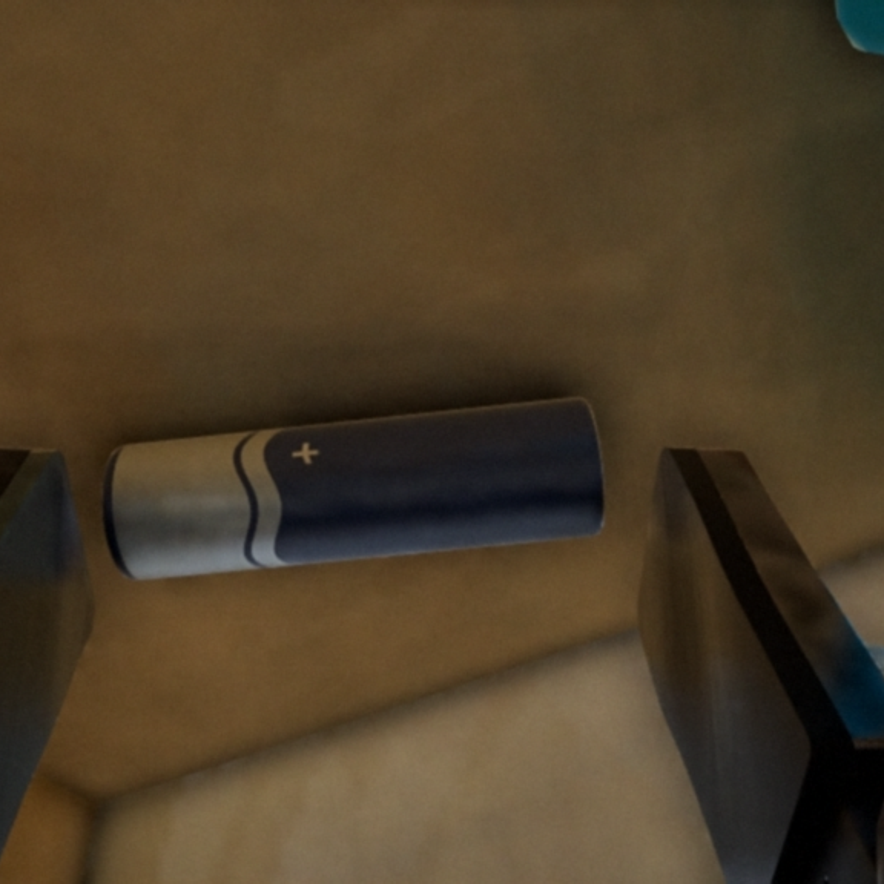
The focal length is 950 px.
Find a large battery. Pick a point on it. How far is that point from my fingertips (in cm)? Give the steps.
Where the fingertips would meet: at (369, 509), depth ~ 9.7 cm
Large battery: at (272, 519), depth ~ 9.1 cm
Forward = object depth - fingertip depth = 9.1 - 9.7 = -0.6 cm
Right of the fingertips ~ -0.9 cm
Down from the fingertips ~ 0.1 cm
Straight-line distance = sqrt(forward**2 + right**2 + down**2) = sqrt((-0.6)**2 + (-0.9)**2 + 0.1**2) = 1.1 cm
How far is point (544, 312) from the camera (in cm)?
9.2
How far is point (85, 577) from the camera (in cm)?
9.4
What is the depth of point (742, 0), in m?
0.072
